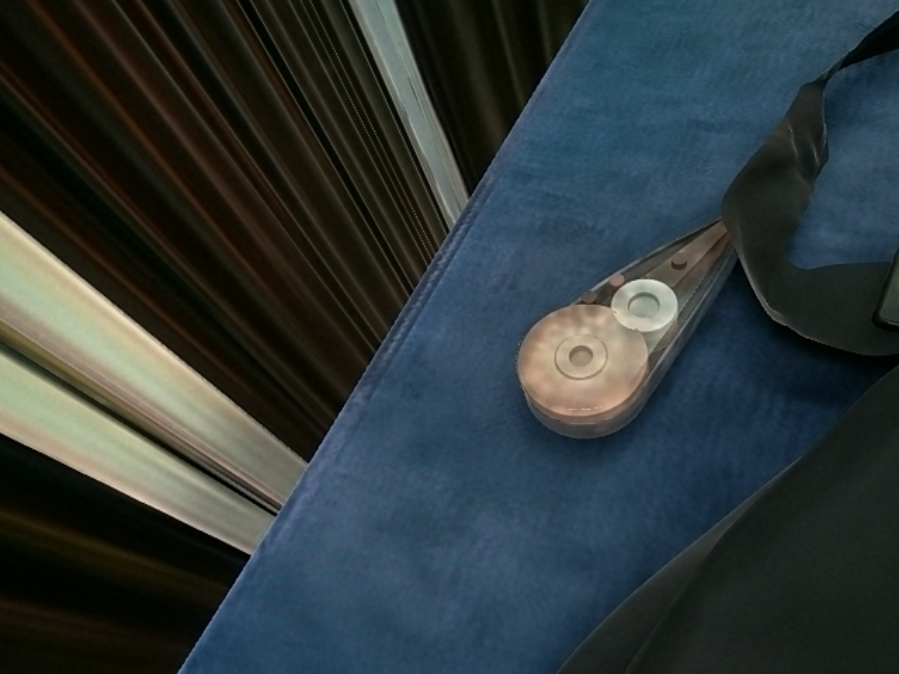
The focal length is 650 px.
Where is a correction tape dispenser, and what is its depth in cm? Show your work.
Pixel: (651, 316)
Endpoints: (597, 272), (671, 366)
Size in pixels = √((671 − 597)² + (366 − 272)²) = 120 px
Real size ≈ 3.2 cm
Depth = focal length × real size ÷ size in pixels = 650 × 3.2 ÷ 120 = 17.3 cm
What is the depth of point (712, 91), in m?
0.233
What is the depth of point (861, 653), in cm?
6.4
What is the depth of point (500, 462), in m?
0.172
